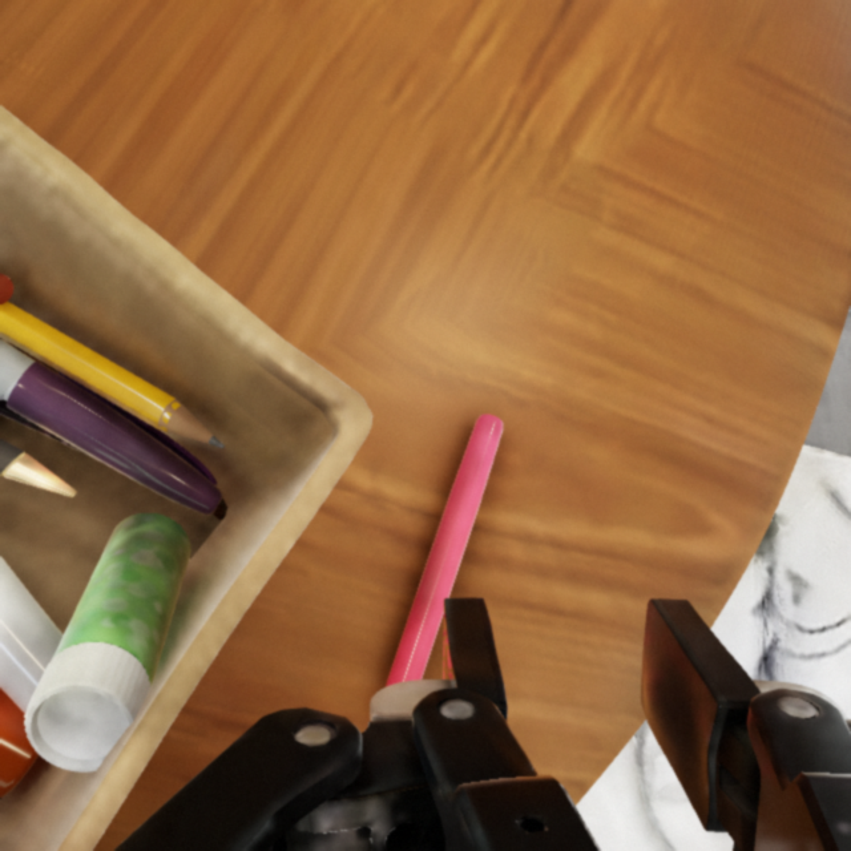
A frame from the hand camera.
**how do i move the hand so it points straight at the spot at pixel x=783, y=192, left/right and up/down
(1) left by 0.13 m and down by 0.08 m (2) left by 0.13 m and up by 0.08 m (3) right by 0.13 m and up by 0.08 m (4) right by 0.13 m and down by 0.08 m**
(3)

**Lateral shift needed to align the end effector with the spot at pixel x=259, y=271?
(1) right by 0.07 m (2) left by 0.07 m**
(2)

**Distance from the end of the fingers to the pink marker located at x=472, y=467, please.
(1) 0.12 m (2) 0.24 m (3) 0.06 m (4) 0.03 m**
(1)

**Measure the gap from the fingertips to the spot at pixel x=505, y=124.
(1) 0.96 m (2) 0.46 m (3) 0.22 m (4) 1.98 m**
(3)

